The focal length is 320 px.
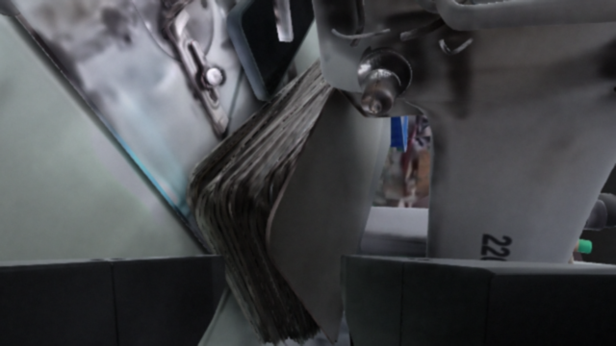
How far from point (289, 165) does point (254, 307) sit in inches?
4.15

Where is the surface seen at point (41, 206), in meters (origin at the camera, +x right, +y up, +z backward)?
(-0.104, -0.013, -0.126)

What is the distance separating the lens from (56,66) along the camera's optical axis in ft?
0.425

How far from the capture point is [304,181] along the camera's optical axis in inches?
6.01

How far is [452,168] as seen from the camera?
6.43 inches

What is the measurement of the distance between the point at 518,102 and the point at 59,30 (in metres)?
0.187

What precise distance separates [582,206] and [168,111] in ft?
0.737

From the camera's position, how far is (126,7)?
0.516 ft

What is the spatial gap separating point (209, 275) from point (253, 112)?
0.200 m

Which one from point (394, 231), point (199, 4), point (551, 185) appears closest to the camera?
point (551, 185)

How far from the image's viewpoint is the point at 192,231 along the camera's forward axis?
206 mm

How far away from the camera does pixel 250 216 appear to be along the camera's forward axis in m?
0.176

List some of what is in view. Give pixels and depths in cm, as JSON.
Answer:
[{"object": "silver edge guide", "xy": [208, 81], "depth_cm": 20.3}, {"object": "grey brown rectangular sheets", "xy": [338, 190], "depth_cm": 20.5}]

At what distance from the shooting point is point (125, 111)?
0.520ft

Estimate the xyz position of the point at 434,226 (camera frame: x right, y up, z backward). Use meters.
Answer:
(0.077, -0.033, -0.197)

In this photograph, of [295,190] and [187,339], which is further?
[295,190]

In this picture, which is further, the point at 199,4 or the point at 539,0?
the point at 199,4

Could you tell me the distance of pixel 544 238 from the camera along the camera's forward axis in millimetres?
182
